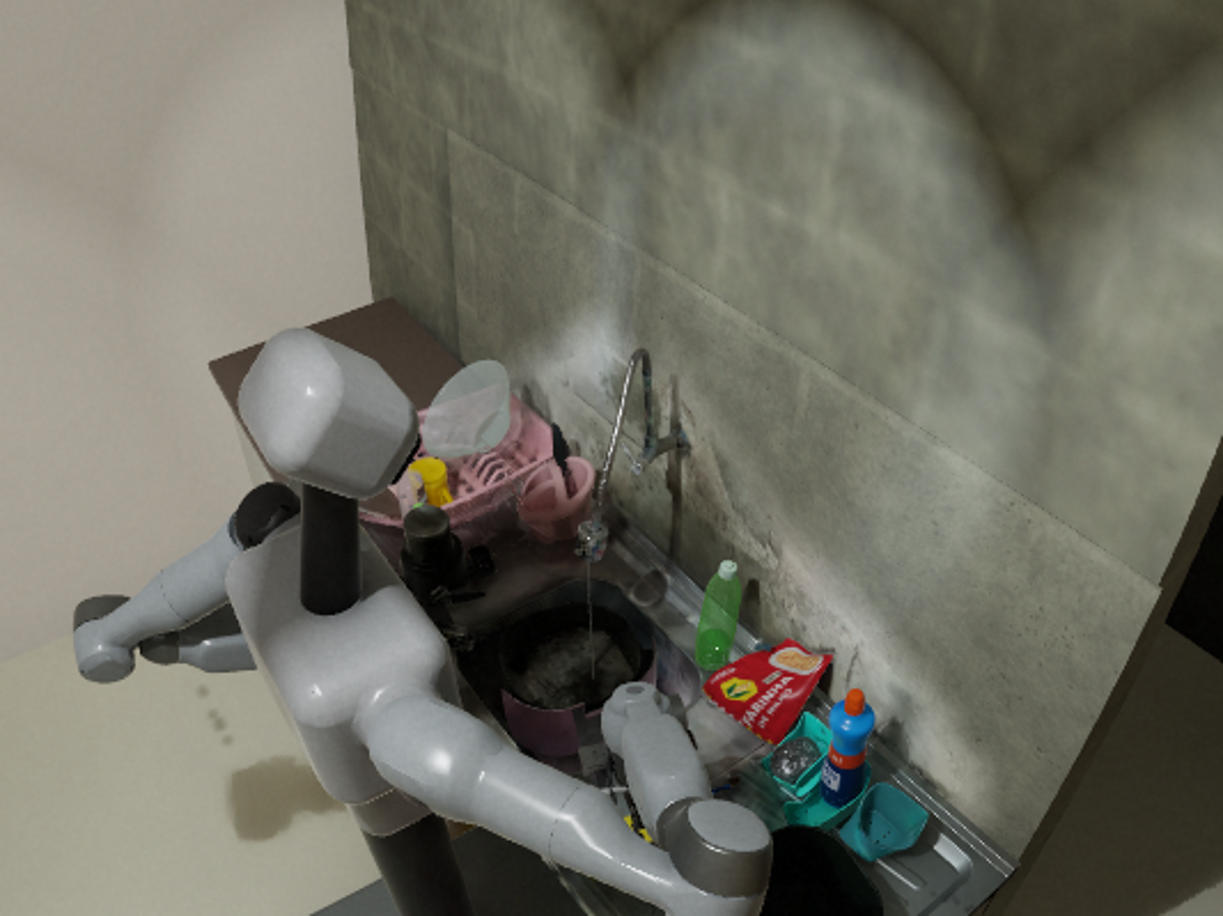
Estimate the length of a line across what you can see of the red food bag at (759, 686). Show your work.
True size ≈ 16.2 cm
Endpoints: (738, 720), (790, 638)
Size in the image = sqrt((790 - 738)^2 + (720 - 638)^2) = 97 px
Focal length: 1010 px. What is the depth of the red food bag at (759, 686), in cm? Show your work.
Depth = focal length * true size / size in the image = 1010 * 16.2 / 97 = 168.7 cm
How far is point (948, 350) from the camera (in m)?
1.195
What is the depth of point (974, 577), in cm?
127.8
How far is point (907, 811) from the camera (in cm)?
140.9
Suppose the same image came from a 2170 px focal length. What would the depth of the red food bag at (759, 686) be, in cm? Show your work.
Depth = focal length * true size / size in the image = 2170 * 16.2 / 97 = 362.4 cm
